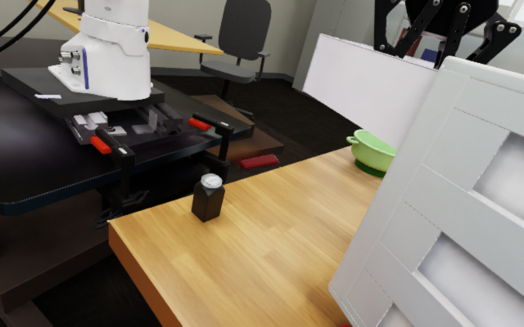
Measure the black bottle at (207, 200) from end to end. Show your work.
Actual size ≈ 7.7 cm
Edges: (203, 223), (213, 174)
Size in the image = √((213 − 203)² + (223 − 174)²) = 50 px
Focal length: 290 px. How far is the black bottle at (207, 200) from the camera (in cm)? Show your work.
Distance from the camera = focal length × actual size ÷ size in the image = 290 × 7.7 ÷ 50 = 44.7 cm
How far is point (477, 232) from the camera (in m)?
0.188
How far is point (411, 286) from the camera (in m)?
0.230
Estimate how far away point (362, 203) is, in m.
0.608
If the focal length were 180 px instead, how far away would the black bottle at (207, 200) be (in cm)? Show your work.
Distance from the camera = focal length × actual size ÷ size in the image = 180 × 7.7 ÷ 50 = 27.7 cm
